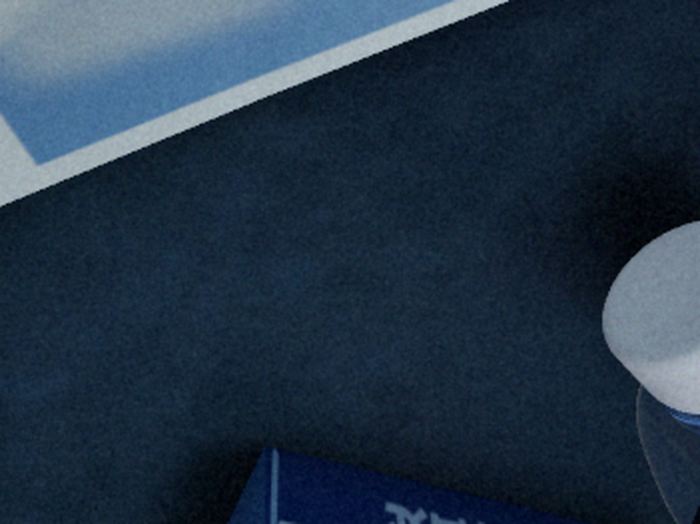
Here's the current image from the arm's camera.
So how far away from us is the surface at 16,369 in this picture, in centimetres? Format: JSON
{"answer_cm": 23.0}
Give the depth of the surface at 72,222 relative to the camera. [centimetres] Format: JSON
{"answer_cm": 20.9}
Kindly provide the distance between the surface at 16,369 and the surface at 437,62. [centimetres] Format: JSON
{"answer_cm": 11.0}
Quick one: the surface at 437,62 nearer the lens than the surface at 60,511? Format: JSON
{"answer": true}
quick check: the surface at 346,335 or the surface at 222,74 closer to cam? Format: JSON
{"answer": "surface at 222,74"}
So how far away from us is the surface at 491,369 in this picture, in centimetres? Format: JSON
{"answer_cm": 23.7}
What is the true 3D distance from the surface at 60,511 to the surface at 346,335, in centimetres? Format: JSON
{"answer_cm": 8.5}
